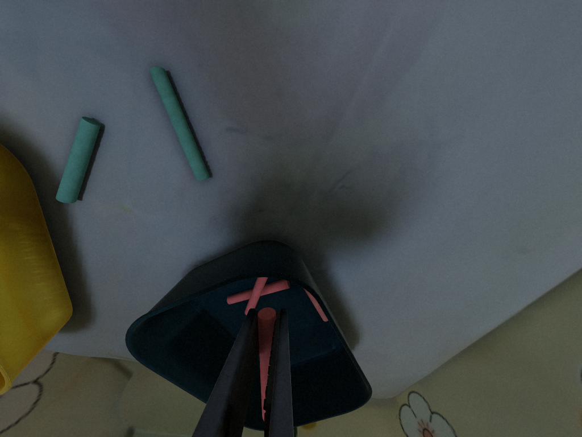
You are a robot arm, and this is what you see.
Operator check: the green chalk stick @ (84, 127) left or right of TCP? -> left
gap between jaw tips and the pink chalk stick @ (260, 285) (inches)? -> 2.8 in
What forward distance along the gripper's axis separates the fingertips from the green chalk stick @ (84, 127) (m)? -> 0.028 m
